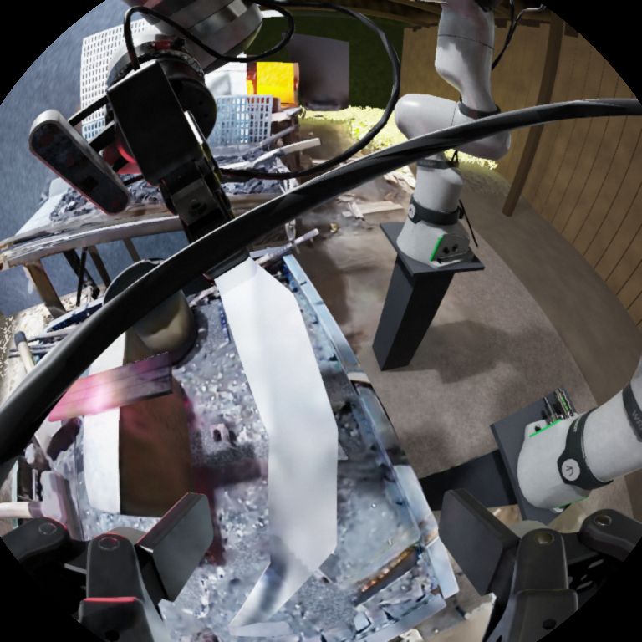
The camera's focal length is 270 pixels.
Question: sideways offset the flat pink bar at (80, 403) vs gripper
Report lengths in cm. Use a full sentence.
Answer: To line the gripper up with the flat pink bar, it needs to move 35.8cm to the left.

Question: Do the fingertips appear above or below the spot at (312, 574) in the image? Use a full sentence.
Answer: In the image, the fingertips are above the spot at (312, 574).

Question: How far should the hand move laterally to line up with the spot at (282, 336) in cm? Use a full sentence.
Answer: The left/right displacement of the spot at (282, 336) relative to the tool tip is 1.7cm to the left.

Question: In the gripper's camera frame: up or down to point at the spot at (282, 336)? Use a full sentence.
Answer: Aiming the end effector at the spot at (282, 336) requires, in the camera image, a move up.

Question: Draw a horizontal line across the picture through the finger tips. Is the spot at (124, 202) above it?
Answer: Yes.

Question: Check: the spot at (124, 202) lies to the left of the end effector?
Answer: yes

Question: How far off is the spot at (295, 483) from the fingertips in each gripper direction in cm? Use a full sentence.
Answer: The fingertips will meet the spot at (295, 483) after a gripper-frame move of 1.3cm to the left, 0.4cm up and 1.3cm forward.

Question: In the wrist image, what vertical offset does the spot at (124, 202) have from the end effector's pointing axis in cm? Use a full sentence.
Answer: For the arm to point straight at the spot at (124, 202), its up/down shift in the gripper's own frame is 18.7cm up.

